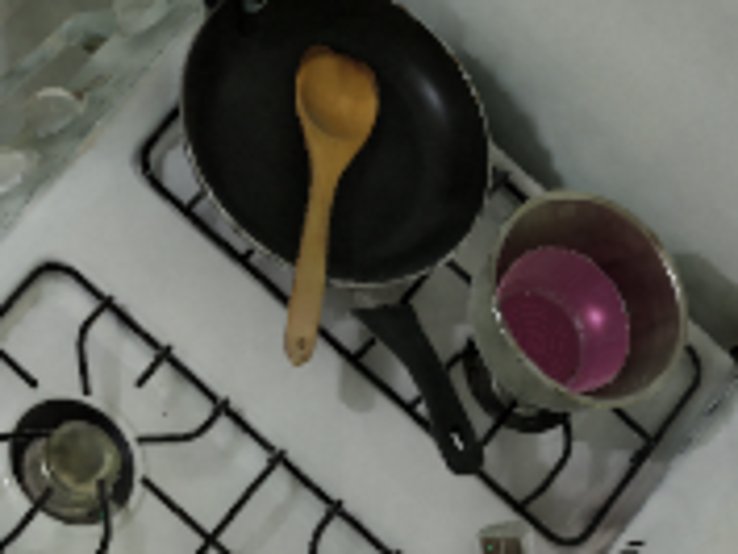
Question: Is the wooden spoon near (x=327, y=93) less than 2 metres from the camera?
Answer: no

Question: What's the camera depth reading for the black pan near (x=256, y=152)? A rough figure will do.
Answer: 3.7 metres

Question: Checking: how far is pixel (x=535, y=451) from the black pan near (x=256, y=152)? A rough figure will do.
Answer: 0.3 metres

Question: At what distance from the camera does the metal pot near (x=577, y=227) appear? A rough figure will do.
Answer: 3.7 metres

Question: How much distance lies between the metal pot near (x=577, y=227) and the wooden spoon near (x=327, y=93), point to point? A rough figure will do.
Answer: 0.2 metres

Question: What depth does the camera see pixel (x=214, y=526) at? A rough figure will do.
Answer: 3.6 metres

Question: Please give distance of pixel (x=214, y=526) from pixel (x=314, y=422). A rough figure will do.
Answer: 0.1 metres

